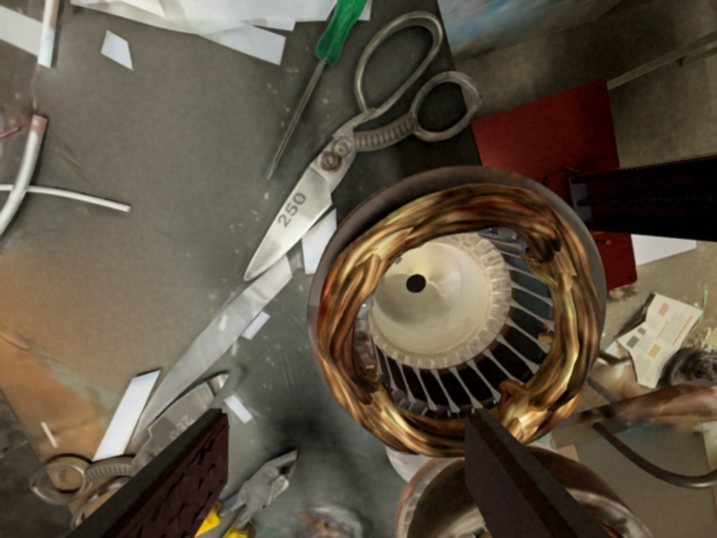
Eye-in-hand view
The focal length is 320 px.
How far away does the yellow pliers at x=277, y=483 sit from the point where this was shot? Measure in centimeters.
It's 30.4 cm away.
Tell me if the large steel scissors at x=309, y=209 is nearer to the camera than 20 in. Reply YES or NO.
YES
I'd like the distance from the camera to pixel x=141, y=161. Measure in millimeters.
The depth is 264 mm.
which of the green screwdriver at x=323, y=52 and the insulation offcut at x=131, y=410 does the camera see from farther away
The insulation offcut is the more distant one.
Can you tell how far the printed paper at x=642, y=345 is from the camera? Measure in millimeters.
Depth: 1214 mm.
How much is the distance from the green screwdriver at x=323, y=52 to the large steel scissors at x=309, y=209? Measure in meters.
That's roughly 0.113 m.
